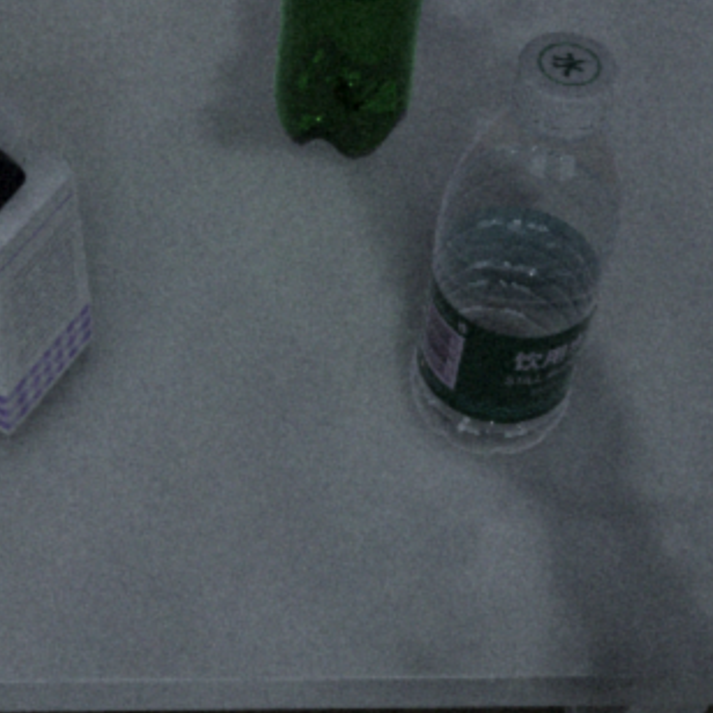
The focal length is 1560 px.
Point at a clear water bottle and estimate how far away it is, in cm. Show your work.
Pixel: (473, 353)
Edges: (433, 255), (601, 293)
Size in the image = sqrt((601 - 433)^2 + (293 - 255)^2) = 172 px
True size ≈ 5.8 cm
Distance from the camera = focal length * true size / size in the image = 1560 * 5.8 / 172 = 52.6 cm
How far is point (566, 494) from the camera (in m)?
0.584
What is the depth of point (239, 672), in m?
0.535
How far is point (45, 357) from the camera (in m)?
0.572
